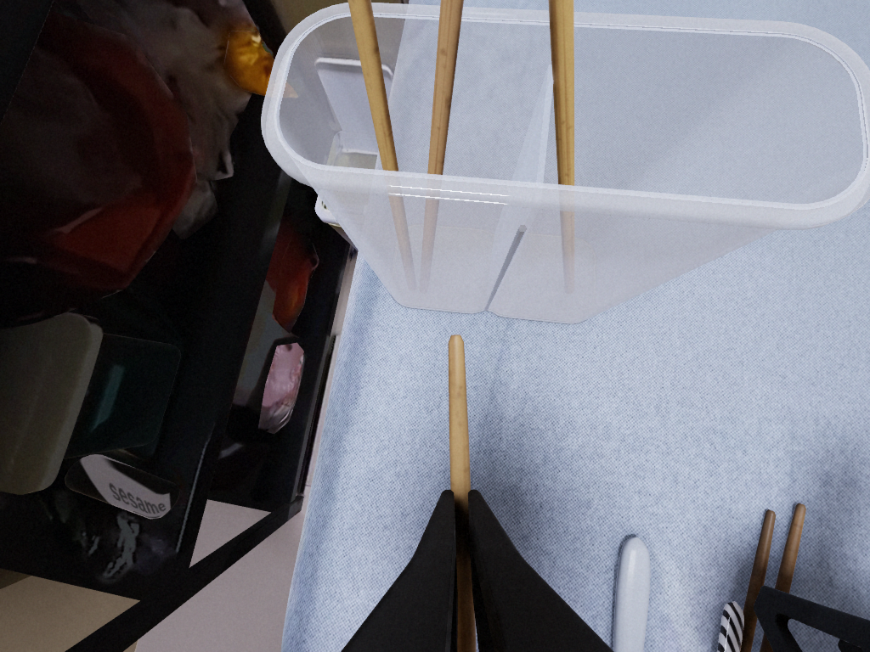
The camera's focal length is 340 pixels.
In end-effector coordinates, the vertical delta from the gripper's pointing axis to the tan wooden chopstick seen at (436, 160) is 10.5 cm up.
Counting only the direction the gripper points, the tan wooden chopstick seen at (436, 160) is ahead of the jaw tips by 6.7 cm.
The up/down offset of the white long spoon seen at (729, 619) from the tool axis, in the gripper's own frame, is 13.5 cm down.
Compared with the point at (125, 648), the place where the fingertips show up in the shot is higher.
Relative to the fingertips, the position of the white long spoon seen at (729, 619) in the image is lower.
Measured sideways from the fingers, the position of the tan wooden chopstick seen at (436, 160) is 0.9 cm to the left.
